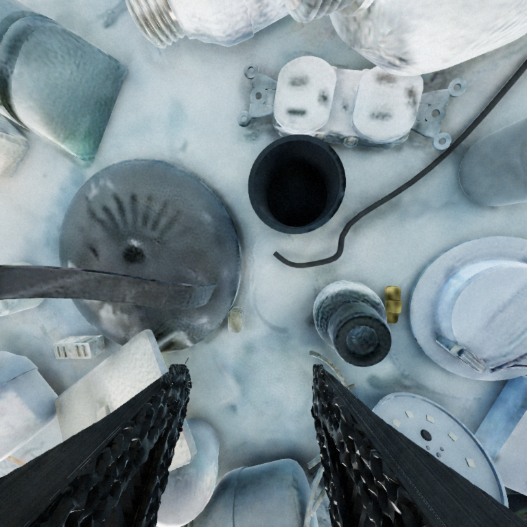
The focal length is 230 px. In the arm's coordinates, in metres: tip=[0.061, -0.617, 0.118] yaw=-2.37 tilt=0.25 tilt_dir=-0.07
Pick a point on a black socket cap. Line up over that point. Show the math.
Black socket cap: at (287, 195)
Spot straight below the gripper: (268, 324)
Gap right in the picture ≈ 0.010 m
Gap up in the picture ≈ 0.077 m
Picture right, in the arm's axes = (cos(yaw), sin(yaw)) = (cos(-2.37), sin(-2.37)) = (-0.717, -0.697)
Picture up, in the arm's axes = (-sin(yaw), cos(yaw)) = (0.697, -0.717)
Move = gap right × picture right + gap up × picture up = 0.010 × (-0.717, -0.697) + 0.077 × (0.697, -0.717) = (0.046, -0.062) m
Target = tip + move = (0.061, -0.617) + (0.046, -0.062) = (0.107, -0.679) m
Length of the move = √(0.046² + (-0.062)²) = 0.077 m
Lined up to begin with (within 0.02 m)? 0.077 ≥ 0.02, so no
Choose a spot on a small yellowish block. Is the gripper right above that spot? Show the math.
Small yellowish block: at (236, 315)
Spot straight below the gripper: (268, 324)
Gap right in the picture ≈ -0.018 m
Gap up in the picture ≈ 0.008 m
Picture right, in the arm's axes = (cos(yaw), sin(yaw)) = (cos(-2.37), sin(-2.37)) = (-0.717, -0.697)
Picture up, in the arm's axes = (-sin(yaw), cos(yaw)) = (0.697, -0.717)
Move = gap right × picture right + gap up × picture up = -0.018 × (-0.717, -0.697) + 0.008 × (0.697, -0.717) = (0.018, 0.007) m
Target = tip + move = (0.061, -0.617) + (0.018, 0.007) = (0.079, -0.610) m
Length of the move = √(0.018² + 0.007²) = 0.019 m
Lined up (within 0.02 m)? 0.019 < 0.02, so yes
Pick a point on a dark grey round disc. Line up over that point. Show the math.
Dark grey round disc: at (151, 261)
Spot straight below the gripper: (268, 324)
Gap right in the picture ≈ -0.070 m
Gap up in the picture ≈ 0.039 m
Picture right, in the arm's axes = (cos(yaw), sin(yaw)) = (cos(-2.37), sin(-2.37)) = (-0.717, -0.697)
Picture up, in the arm's axes = (-sin(yaw), cos(yaw)) = (0.697, -0.717)
Move = gap right × picture right + gap up × picture up = -0.070 × (-0.717, -0.697) + 0.039 × (0.697, -0.717) = (0.077, 0.021) m
Target = tip + move = (0.061, -0.617) + (0.077, 0.021) = (0.138, -0.596) m
Length of the move = √(0.077² + 0.021²) = 0.080 m
Lined up to begin with (within 0.02 m)? 0.080 ≥ 0.02, so no
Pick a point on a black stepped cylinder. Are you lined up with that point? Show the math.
Black stepped cylinder: at (349, 305)
Spot straight below the gripper: (268, 324)
Gap right in the picture ≈ 0.042 m
Gap up in the picture ≈ 0.025 m
Picture right, in the arm's axes = (cos(yaw), sin(yaw)) = (cos(-2.37), sin(-2.37)) = (-0.717, -0.697)
Picture up, in the arm's axes = (-sin(yaw), cos(yaw)) = (0.697, -0.717)
Move = gap right × picture right + gap up × picture up = 0.042 × (-0.717, -0.697) + 0.025 × (0.697, -0.717) = (-0.013, -0.047) m
Target = tip + move = (0.061, -0.617) + (-0.013, -0.047) = (0.048, -0.664) m
Length of the move = √((-0.013)² + (-0.047)²) = 0.049 m
Lined up (within 0.02 m)? 0.049 ≥ 0.02, so no
